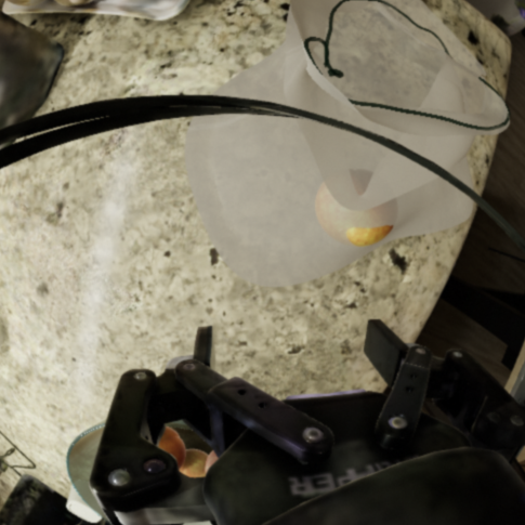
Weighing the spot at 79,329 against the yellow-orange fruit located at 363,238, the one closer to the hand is the yellow-orange fruit located at 363,238.
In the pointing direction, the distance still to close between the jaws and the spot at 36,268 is 14.6 centimetres.
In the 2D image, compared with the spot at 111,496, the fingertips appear higher.
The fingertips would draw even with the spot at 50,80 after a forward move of 13.4 centimetres.
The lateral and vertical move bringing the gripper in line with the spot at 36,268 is 26.0 centimetres to the left and 0.9 centimetres up.
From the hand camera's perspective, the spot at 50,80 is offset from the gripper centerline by 22.3 centimetres up.
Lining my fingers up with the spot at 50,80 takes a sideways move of 22.3 centimetres to the left.
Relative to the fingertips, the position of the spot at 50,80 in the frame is higher.
